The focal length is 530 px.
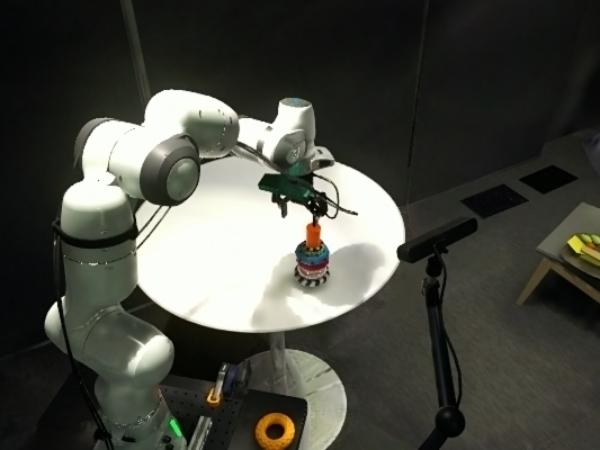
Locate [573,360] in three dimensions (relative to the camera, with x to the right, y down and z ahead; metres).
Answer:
(1.372, 0.681, 2.598)

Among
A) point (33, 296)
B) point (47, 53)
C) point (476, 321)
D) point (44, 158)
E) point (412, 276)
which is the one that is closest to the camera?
point (47, 53)

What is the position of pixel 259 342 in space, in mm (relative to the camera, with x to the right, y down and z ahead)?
(-208, 606, 2730)

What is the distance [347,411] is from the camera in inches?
95.07

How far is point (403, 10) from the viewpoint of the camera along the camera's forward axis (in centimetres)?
268.7

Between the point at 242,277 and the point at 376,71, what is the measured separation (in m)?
1.684

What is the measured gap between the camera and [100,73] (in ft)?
7.056

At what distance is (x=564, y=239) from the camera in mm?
2673

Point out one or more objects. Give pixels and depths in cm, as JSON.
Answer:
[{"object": "yellow ring", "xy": [285, 423], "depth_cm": 120.8}, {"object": "ring stacking rack", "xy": [302, 281], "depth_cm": 153.3}, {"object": "blue ring", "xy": [305, 258], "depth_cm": 148.2}]

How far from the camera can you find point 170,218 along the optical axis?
180.3 cm

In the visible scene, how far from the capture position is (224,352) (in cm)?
268.6

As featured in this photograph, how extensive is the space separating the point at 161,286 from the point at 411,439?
138.9cm

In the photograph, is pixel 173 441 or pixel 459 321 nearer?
pixel 173 441

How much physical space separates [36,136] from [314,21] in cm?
131.5

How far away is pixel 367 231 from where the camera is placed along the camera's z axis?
5.713 ft

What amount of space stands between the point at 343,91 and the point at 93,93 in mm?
1243

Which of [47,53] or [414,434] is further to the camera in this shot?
[414,434]

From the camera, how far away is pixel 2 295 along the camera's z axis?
2.493m
